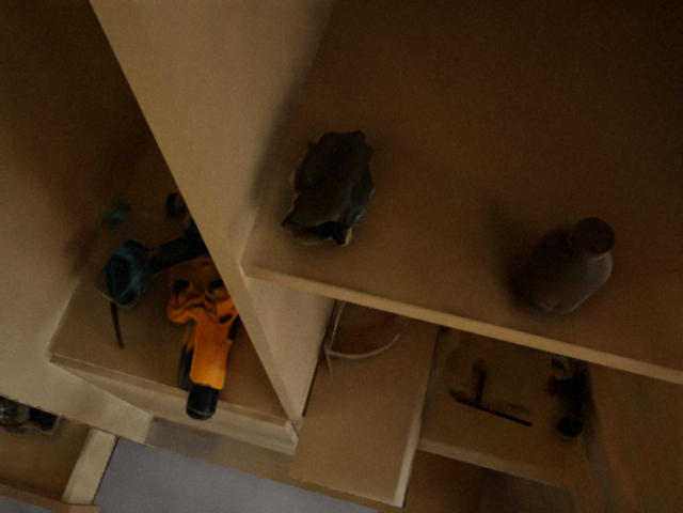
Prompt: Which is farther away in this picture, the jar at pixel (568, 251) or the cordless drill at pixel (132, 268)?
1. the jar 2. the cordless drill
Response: 2. the cordless drill

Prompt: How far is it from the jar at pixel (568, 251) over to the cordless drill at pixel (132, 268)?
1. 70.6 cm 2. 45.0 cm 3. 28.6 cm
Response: 1. 70.6 cm

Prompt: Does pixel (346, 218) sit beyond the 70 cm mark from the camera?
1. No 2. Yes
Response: 1. No

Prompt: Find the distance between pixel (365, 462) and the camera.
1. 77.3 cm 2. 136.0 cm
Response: 1. 77.3 cm

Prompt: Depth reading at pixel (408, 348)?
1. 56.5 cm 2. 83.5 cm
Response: 2. 83.5 cm

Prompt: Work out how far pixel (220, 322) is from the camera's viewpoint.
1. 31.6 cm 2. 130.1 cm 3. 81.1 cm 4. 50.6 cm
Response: 3. 81.1 cm

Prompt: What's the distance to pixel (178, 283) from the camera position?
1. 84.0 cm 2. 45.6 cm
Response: 1. 84.0 cm

